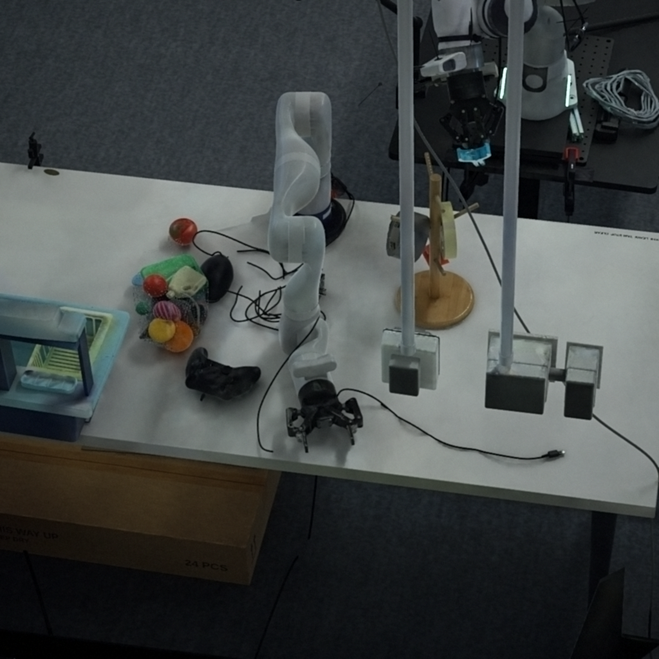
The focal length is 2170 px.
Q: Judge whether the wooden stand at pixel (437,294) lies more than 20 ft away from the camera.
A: No
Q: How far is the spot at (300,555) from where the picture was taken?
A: 16.5 ft
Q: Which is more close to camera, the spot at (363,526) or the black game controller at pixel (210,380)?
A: The black game controller at pixel (210,380)
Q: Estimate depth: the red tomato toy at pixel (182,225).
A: 15.3 ft
